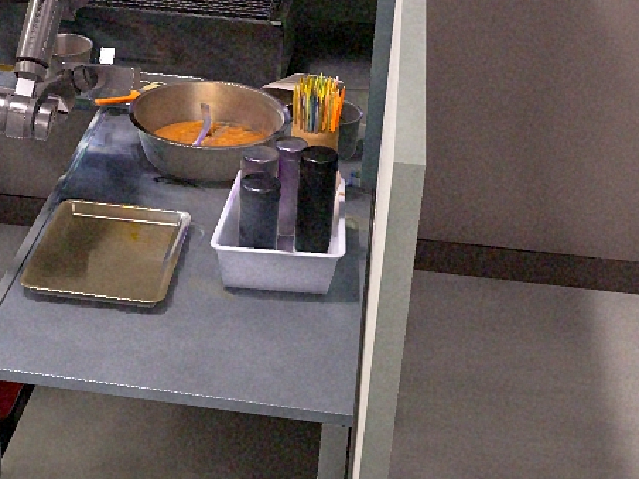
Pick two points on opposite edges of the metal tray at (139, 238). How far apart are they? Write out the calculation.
Actual span ~ 25.3 cm
Edge pixels: (38, 243), (176, 260)
Span in the image = sqrt((176 - 38)**2 + (260 - 243)**2) = 139 px
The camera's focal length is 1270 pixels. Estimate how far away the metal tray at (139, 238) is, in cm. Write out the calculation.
Distance from the camera = focal length * actual span / span in the image = 1270 * 25.3 / 139 = 231.2 cm
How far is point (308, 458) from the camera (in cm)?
218.2
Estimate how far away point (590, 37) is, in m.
3.307
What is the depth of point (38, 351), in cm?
203.5
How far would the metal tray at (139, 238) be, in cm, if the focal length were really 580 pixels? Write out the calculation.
Distance from the camera = focal length * actual span / span in the image = 580 * 25.3 / 139 = 105.6 cm
